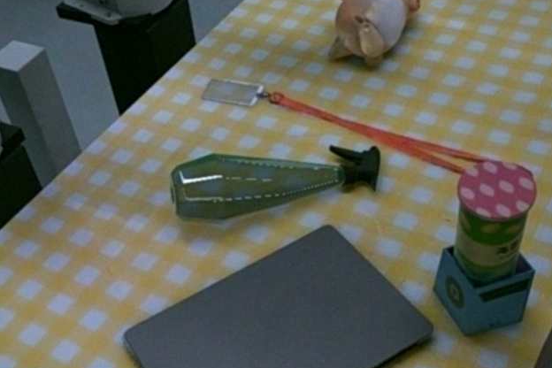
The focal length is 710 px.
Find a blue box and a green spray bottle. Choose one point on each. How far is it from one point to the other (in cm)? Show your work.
Blue box: at (494, 310), depth ≈ 78.9 cm
Green spray bottle: at (211, 184), depth ≈ 90.6 cm
Gap across the image ≈ 35.3 cm
Depth gap = 90.6 − 78.9 = 11.7 cm
Straight-line distance = √(gap across the image² + depth gap²) = √(35.3² + 11.7²) = 37.2 cm
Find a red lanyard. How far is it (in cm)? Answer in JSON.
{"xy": [250, 92], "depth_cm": 117.4}
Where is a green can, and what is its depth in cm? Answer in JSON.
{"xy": [497, 255], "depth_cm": 70.8}
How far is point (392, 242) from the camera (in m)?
0.918
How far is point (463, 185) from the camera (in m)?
0.685
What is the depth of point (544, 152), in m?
1.000
